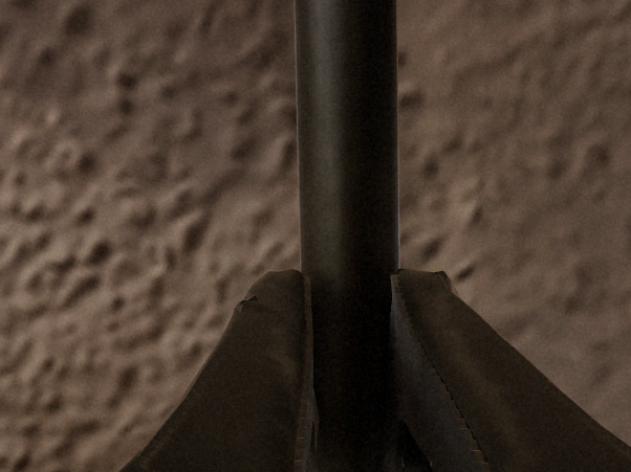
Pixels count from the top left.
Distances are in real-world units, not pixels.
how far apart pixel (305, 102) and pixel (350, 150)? It comes to 6 mm.
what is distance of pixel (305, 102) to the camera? Estimated at 78 mm.
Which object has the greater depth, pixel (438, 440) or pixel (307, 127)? Pixel (307, 127) is deeper.
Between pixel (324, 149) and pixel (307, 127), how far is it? It's about 3 mm.
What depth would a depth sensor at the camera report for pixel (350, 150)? Close to 77 mm.
